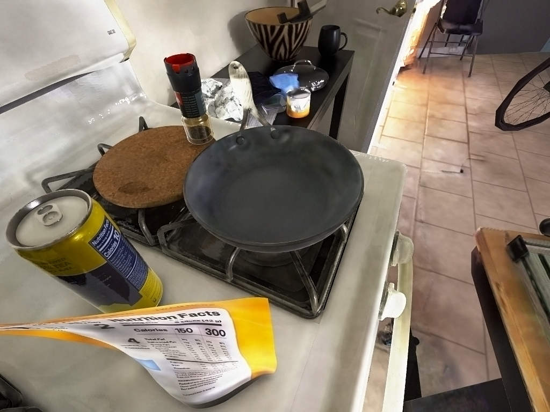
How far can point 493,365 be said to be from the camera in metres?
1.01

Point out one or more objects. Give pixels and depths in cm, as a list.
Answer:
- dark grey frying pan [244, 193]: 34.1 cm
- black mug [333, 31]: 111.5 cm
- burner knob [395, 303]: 33.4 cm
- spice shaker [189, 70]: 32.7 cm

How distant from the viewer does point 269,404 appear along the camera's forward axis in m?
0.23

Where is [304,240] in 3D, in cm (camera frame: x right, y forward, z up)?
(2.7, 23.9, -3.1)

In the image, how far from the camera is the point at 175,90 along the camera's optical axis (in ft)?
1.13

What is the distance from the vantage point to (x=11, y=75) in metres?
0.35

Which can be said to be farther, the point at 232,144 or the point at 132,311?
the point at 232,144

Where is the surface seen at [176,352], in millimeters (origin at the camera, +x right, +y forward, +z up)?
(-58, 155, -87)

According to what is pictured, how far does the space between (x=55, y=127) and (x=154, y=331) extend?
0.48 metres

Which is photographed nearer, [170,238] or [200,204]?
[200,204]

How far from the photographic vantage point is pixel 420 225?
146.3 cm

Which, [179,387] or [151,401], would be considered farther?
[151,401]

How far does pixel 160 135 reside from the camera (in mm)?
429

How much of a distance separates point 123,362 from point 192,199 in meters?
0.17

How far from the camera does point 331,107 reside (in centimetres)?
172.7

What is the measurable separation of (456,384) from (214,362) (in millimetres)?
1221

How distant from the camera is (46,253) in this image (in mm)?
171

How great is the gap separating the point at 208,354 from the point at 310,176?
259mm
